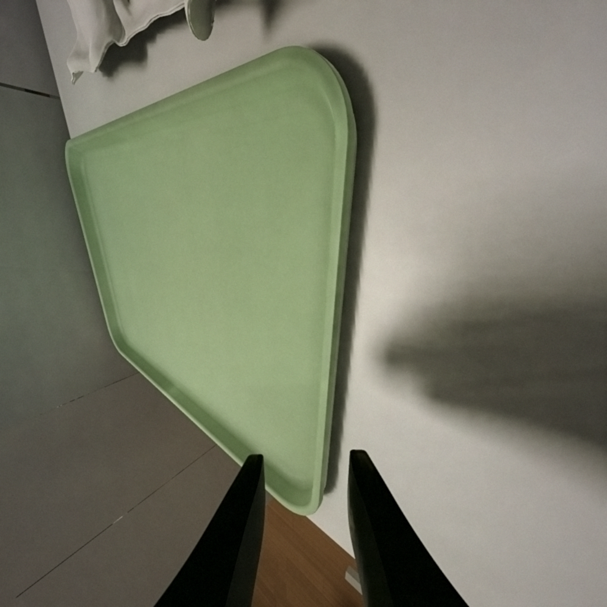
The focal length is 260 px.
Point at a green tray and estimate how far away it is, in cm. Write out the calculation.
Location: (237, 210)
Edges: (195, 84), (307, 515)
Span in the image = √((307 − 195)² + (515 − 84)²) = 445 px
Physical span ≈ 26.6 cm
Depth = focal length × physical span / span in the image = 260 × 26.6 / 445 = 15.5 cm
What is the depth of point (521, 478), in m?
0.100
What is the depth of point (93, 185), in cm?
30.0
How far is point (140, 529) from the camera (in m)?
0.631
